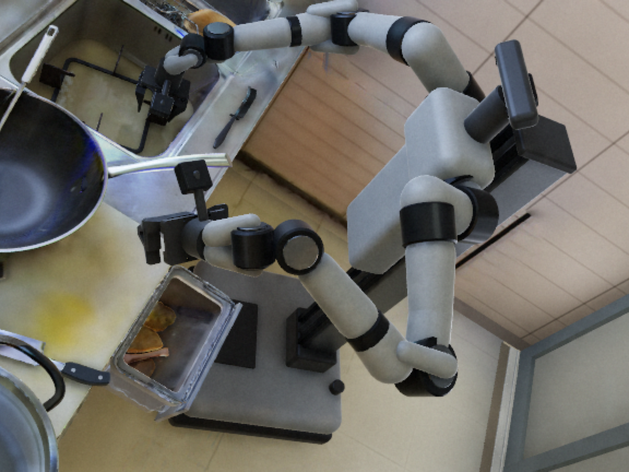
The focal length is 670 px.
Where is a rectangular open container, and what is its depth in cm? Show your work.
Position in the image: (203, 315)
Opposite edges: (135, 406), (212, 286)
Size in the image = √((212 - 135)² + (406 - 286)²) = 143 px
True size ≈ 26.9 cm
Depth = focal length · true size / size in the image = 670 · 26.9 / 143 = 126.0 cm
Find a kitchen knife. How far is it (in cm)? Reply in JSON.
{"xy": [90, 375], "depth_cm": 103.2}
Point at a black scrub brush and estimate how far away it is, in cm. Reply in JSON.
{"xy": [218, 141], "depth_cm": 140.5}
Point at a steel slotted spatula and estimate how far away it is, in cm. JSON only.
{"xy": [35, 65], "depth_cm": 114.8}
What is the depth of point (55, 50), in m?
1.487
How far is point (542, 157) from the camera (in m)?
1.171
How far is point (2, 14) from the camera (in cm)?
131.7
